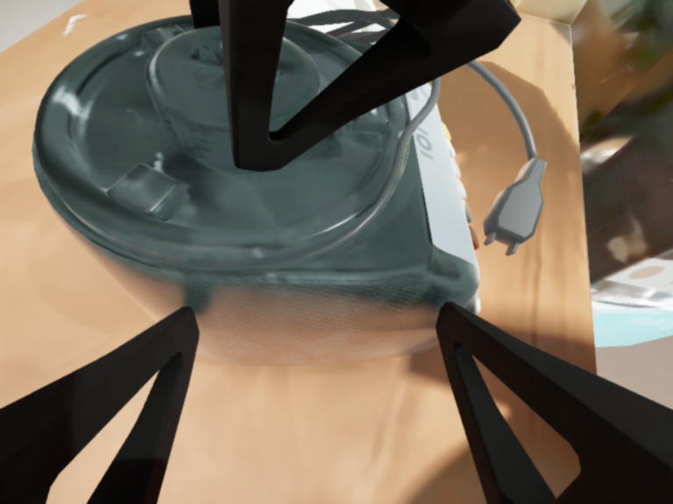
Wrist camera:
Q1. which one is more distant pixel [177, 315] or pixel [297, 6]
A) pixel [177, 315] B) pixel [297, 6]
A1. B)

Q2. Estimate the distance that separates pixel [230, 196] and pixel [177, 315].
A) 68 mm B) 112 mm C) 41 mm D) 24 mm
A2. C)

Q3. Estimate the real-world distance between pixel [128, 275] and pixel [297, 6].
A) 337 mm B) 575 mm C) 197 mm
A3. A)

